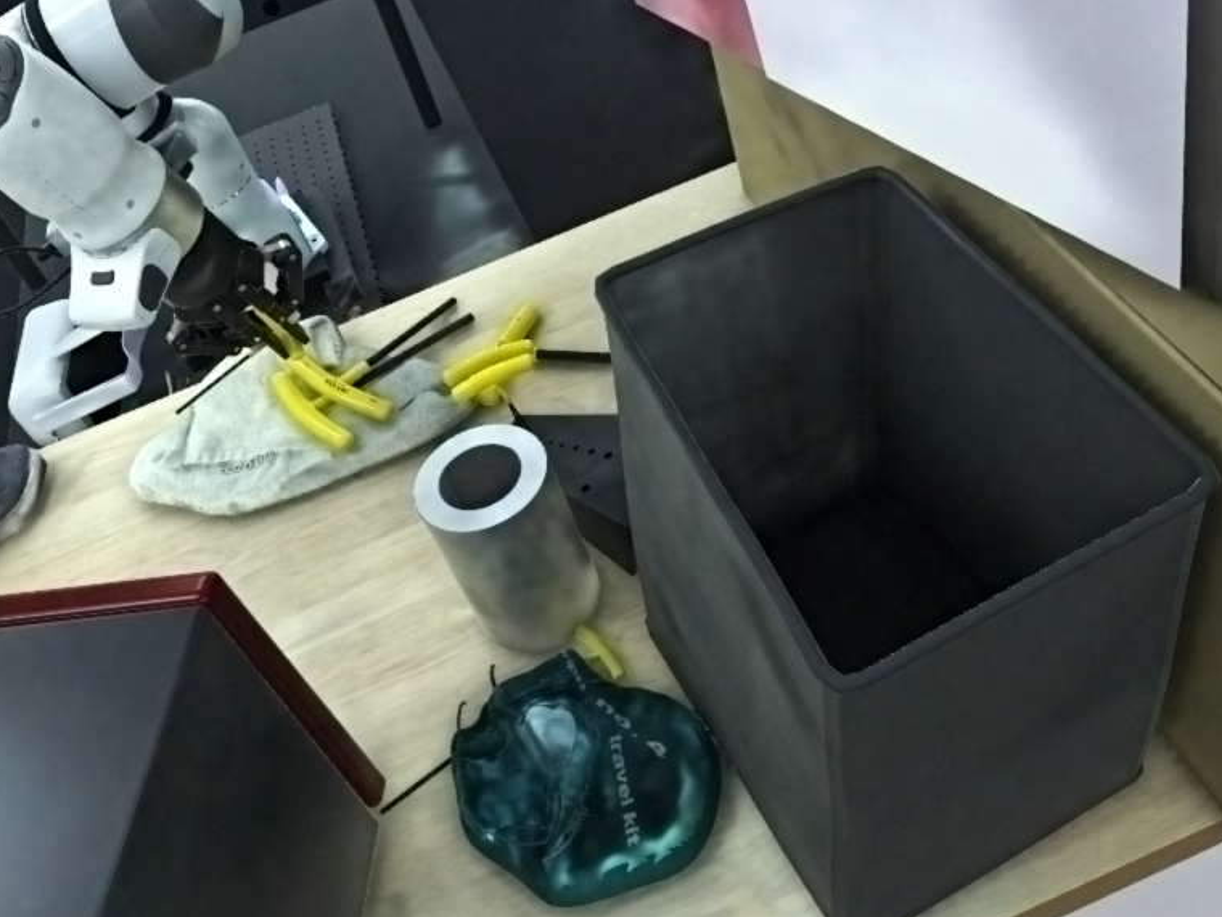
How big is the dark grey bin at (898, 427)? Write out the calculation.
Physical size: about 41.2 cm
Edges: (725, 220), (1091, 808)
Apparent size = sqrt((1091 - 725)^2 + (808 - 220)^2) = 693 px
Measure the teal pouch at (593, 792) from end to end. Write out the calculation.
Physical size: about 19.7 cm
Edges: (456, 726), (704, 846)
Apparent size = sqrt((704 - 456)^2 + (846 - 726)^2) = 276 px
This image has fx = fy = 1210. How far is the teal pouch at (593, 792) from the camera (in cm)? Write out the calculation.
Distance from the camera = focal length * physical size / apparent size = 1210 * 19.7 / 276 = 86.4 cm
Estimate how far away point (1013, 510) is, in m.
0.757
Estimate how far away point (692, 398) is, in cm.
82.0
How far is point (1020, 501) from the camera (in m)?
0.742
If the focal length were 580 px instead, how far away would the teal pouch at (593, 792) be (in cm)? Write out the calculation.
Distance from the camera = focal length * physical size / apparent size = 580 * 19.7 / 276 = 41.4 cm
